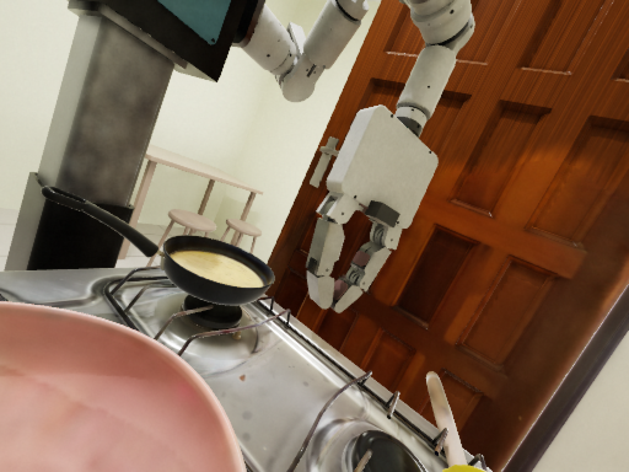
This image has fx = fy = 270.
- How far off is pixel (433, 43) from whoever took this picture (mm)?
- 392 millimetres
- Camera distance of the wooden spatula at (440, 412) (mm)?
- 315 millimetres
- Okay, pixel (489, 65) versus the black wire grate at (393, 402): which one's closer to the camera?
- the black wire grate at (393, 402)
- If you measured from the camera, would the black frying pan at (235, 298) or pixel (328, 15) be closer?
- the black frying pan at (235, 298)
